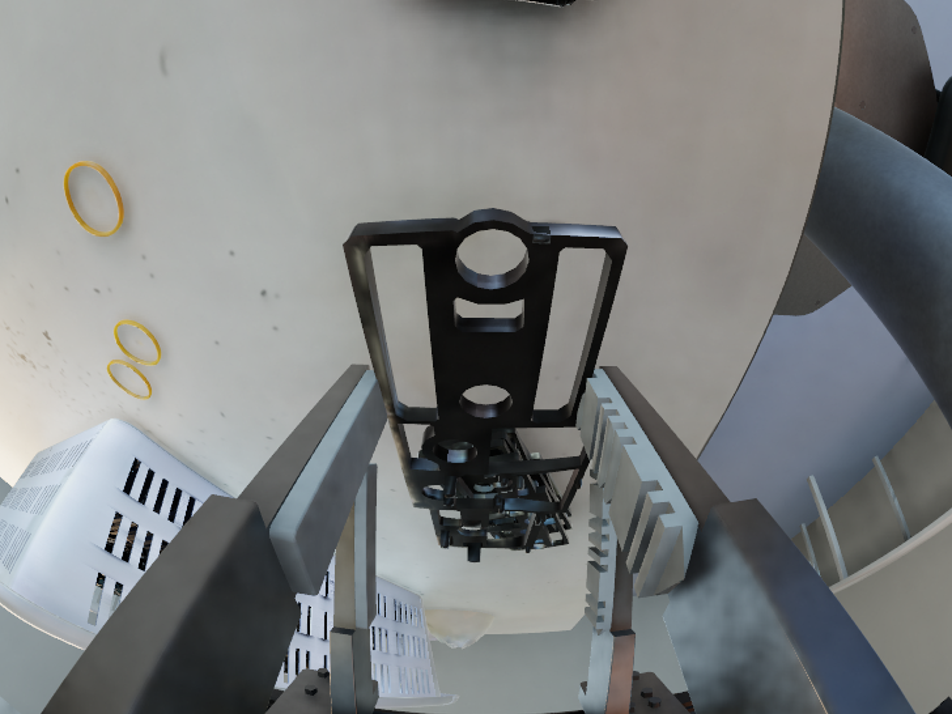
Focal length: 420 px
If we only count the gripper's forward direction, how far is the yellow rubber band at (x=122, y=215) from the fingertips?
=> About 40 mm.
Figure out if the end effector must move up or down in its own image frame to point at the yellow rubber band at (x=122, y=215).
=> That's a move up.
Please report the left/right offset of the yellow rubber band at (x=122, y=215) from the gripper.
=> It's 125 mm left.
